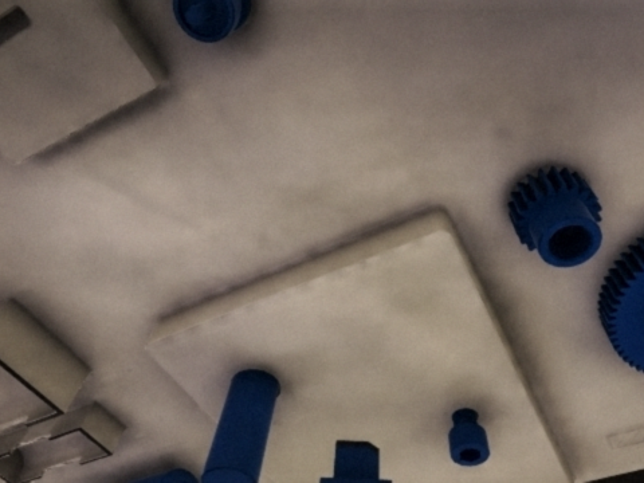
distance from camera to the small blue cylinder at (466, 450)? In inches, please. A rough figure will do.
7 in.
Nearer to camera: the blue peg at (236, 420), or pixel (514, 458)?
The blue peg at (236, 420).
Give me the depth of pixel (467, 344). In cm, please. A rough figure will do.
16 cm.
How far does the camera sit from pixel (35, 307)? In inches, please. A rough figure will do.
7 in.
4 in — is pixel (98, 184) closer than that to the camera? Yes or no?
No.
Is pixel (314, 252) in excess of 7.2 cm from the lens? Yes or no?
Yes.
